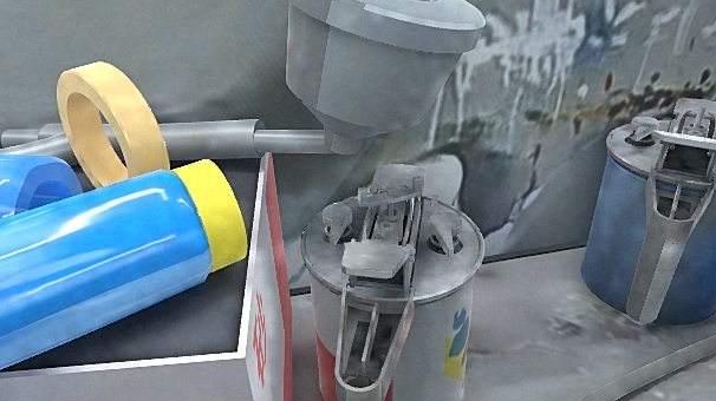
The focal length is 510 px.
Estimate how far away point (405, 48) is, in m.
0.223
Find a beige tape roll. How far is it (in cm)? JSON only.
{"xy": [144, 132], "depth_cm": 24.5}
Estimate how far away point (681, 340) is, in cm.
40.5
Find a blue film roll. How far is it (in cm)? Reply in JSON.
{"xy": [101, 241], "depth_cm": 18.4}
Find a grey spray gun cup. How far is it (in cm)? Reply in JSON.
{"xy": [369, 26], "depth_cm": 21.4}
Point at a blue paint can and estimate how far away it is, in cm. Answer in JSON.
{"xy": [653, 250], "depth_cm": 33.2}
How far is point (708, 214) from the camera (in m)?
0.366
